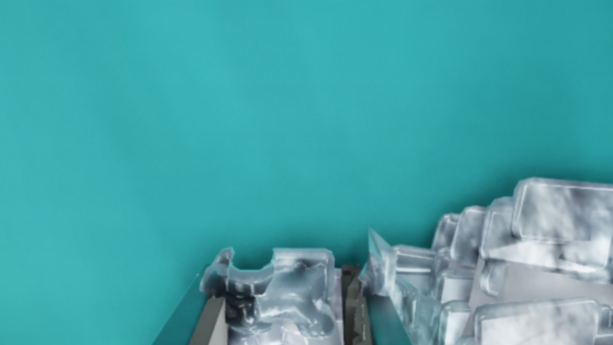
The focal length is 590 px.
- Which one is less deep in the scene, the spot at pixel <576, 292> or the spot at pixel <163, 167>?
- the spot at pixel <576, 292>
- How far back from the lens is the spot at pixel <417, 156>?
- around 127 millimetres
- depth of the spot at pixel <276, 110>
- around 126 millimetres
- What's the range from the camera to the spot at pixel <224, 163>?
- around 128 millimetres
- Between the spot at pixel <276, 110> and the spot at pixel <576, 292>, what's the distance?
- around 68 millimetres
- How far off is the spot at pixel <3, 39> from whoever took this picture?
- around 124 millimetres
